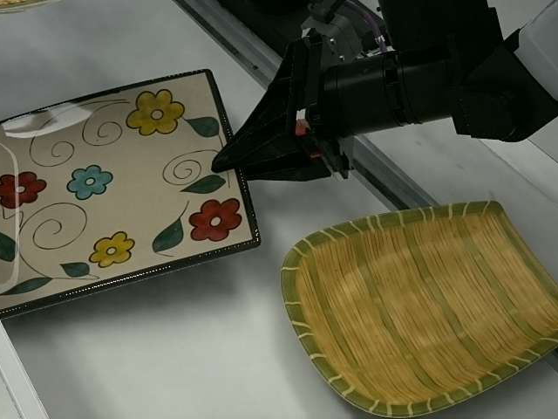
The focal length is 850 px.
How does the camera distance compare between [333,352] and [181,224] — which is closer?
[333,352]

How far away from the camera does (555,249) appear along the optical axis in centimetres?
71.2

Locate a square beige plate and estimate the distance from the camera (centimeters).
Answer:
(109,228), 66.6 centimeters

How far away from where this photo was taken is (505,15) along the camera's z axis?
919 mm

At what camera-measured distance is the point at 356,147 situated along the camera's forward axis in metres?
0.796

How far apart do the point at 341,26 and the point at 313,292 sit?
225 mm

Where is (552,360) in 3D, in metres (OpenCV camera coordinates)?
(0.210, 0.116, 0.658)

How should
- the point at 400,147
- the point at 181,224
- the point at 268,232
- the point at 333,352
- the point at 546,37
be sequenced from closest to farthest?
the point at 546,37 → the point at 333,352 → the point at 181,224 → the point at 268,232 → the point at 400,147

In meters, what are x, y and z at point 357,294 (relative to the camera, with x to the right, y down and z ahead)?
(0.061, 0.066, 0.661)

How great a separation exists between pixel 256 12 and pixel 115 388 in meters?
0.421

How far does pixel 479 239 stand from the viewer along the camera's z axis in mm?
689

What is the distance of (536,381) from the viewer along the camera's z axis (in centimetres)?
63.0

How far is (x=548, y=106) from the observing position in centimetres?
53.9

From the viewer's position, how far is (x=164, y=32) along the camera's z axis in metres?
0.869

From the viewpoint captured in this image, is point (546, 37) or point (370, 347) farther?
point (370, 347)

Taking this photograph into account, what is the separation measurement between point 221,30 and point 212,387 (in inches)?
16.81

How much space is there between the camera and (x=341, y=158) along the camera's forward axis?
2.207 feet

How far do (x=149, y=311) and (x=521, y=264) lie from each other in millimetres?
293
